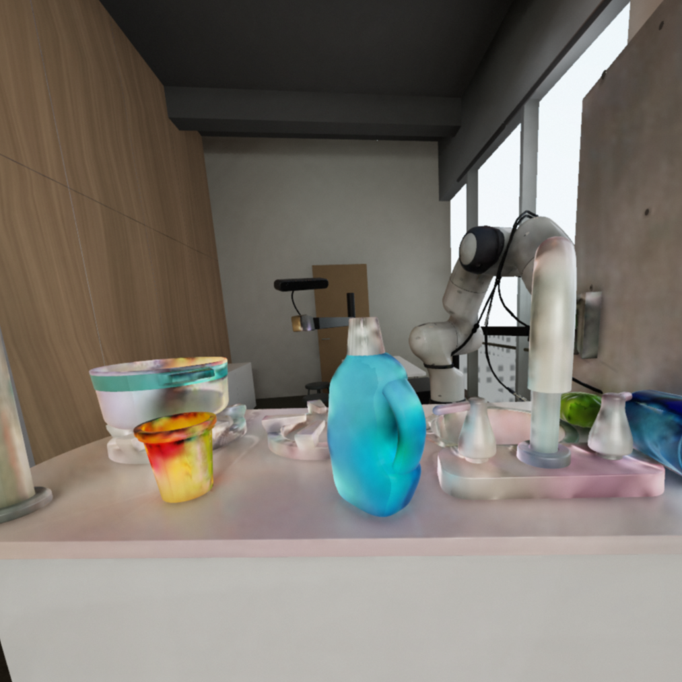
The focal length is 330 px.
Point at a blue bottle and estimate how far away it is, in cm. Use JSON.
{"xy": [382, 462], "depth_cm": 20.0}
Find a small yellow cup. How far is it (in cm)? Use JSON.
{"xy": [185, 471], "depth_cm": 23.6}
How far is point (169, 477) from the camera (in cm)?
23.3
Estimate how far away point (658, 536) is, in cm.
18.4
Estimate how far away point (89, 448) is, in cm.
36.0
